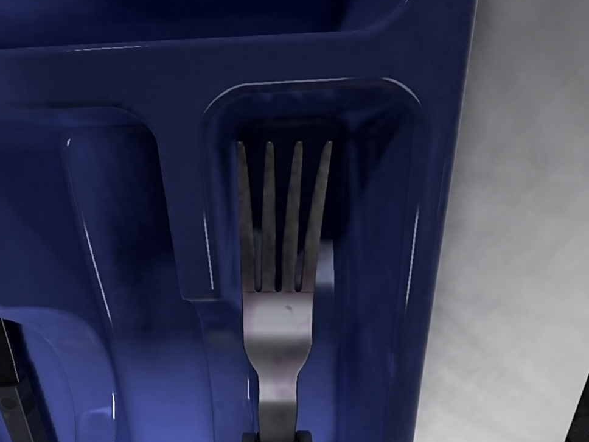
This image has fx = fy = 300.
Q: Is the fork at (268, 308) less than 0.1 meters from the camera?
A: yes
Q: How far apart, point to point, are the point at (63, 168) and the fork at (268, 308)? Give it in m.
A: 0.100 meters
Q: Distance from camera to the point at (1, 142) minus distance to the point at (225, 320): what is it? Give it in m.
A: -0.043 meters
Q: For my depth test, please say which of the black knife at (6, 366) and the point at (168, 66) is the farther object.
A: the black knife at (6, 366)
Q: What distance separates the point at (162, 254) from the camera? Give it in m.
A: 0.127 meters
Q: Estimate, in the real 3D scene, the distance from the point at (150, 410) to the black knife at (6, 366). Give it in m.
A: 0.071 meters
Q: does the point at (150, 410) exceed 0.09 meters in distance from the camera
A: yes
